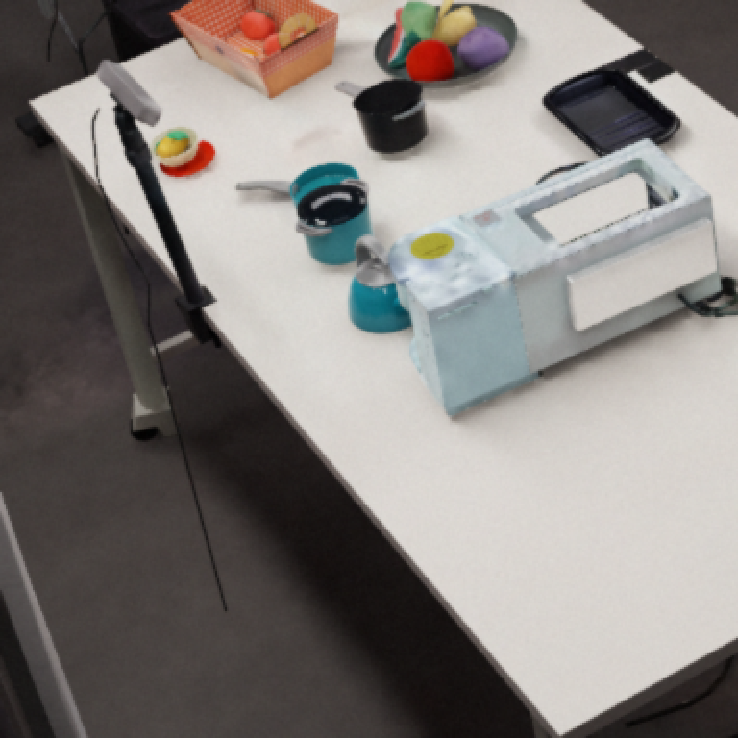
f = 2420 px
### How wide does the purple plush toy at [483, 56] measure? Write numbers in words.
eight centimetres

